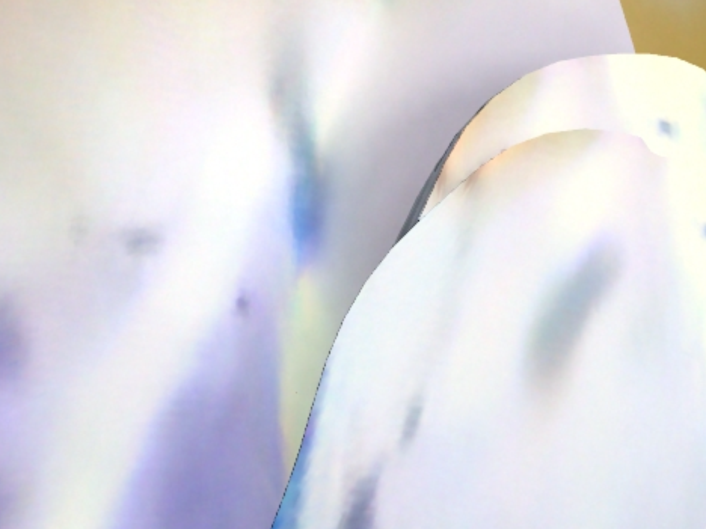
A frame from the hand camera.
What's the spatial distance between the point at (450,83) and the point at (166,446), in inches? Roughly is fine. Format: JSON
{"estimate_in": 8}
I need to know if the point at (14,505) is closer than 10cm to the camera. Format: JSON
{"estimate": false}
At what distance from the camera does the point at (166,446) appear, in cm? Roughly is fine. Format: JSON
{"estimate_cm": 23}
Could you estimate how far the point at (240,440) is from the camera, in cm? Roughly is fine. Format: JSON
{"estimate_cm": 24}
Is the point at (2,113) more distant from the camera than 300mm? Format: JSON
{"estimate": false}
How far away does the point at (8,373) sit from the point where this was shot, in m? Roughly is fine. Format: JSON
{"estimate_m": 0.21}
